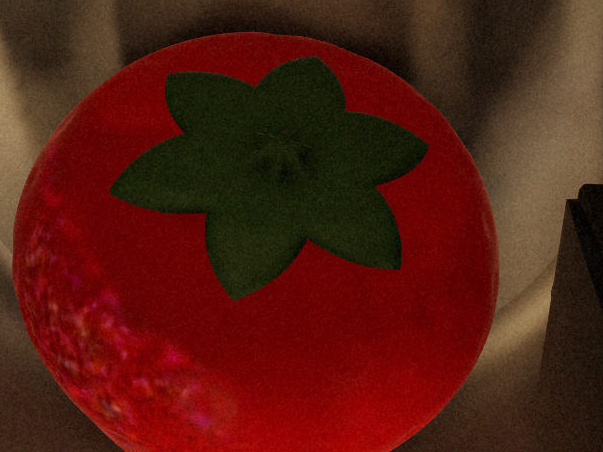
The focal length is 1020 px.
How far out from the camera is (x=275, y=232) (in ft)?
0.249

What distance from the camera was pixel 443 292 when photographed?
0.258ft

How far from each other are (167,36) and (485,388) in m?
0.057

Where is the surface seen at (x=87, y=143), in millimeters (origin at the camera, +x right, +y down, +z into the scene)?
(-17, -6, 81)

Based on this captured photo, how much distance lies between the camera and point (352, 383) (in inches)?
2.97

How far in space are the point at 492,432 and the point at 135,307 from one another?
2.49 inches

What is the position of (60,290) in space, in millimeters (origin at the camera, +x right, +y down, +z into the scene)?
(-18, 5, 77)

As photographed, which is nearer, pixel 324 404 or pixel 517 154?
pixel 324 404

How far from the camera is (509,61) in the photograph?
0.104 meters

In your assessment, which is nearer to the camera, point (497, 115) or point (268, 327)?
point (268, 327)

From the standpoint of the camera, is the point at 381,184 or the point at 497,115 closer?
the point at 381,184

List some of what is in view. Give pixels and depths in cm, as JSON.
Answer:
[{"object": "red strawberry", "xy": [192, 281], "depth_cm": 7.5}]

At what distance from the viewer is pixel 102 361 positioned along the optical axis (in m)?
0.076

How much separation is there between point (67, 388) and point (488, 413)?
0.061 metres

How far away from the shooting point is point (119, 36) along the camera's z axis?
0.343ft

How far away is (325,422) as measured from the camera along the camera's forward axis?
77 millimetres

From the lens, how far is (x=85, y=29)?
104 mm
